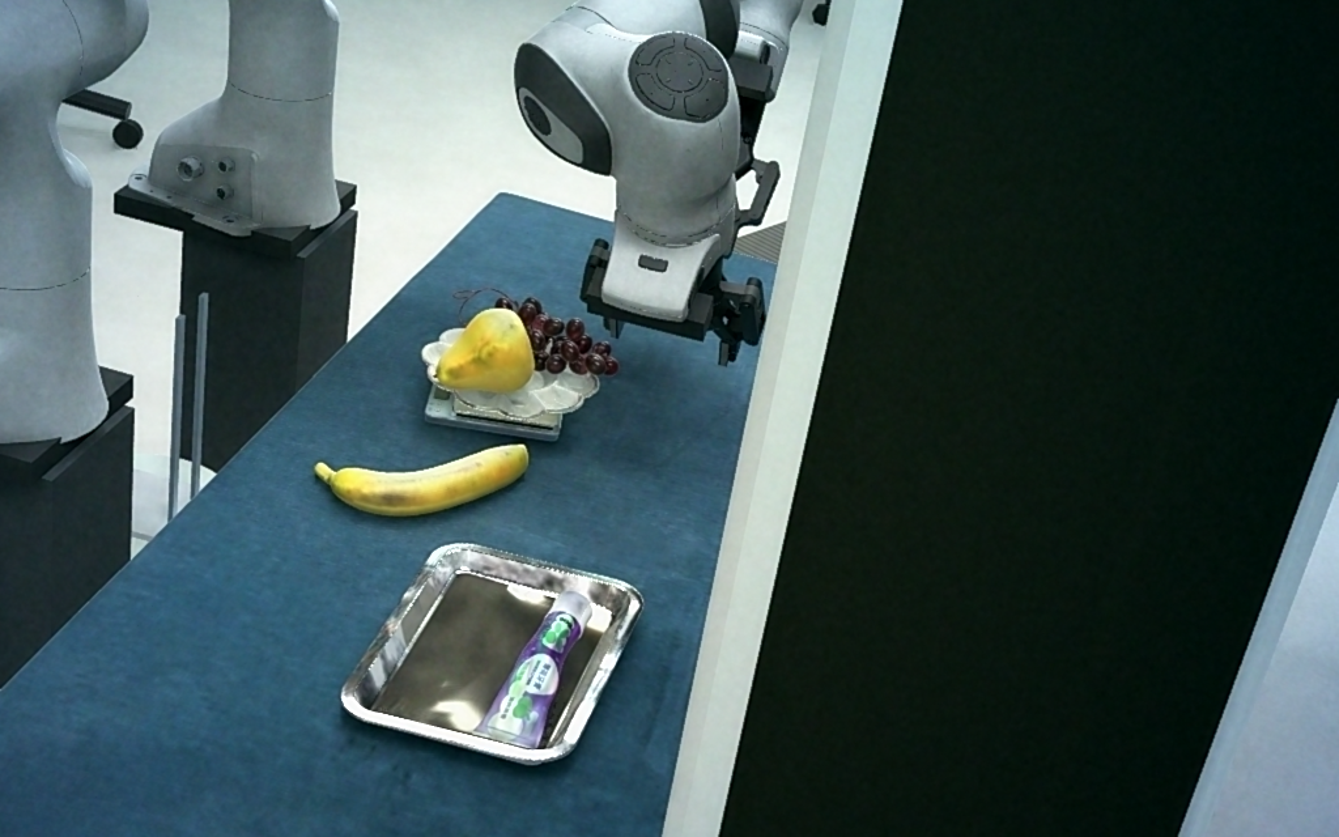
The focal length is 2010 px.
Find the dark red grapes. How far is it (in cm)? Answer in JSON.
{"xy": [561, 351], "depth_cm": 187.2}
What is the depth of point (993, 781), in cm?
112.5
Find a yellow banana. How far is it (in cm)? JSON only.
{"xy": [395, 495], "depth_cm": 168.7}
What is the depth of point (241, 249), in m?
2.12
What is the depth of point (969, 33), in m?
0.79
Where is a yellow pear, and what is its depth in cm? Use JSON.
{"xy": [488, 365], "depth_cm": 179.8}
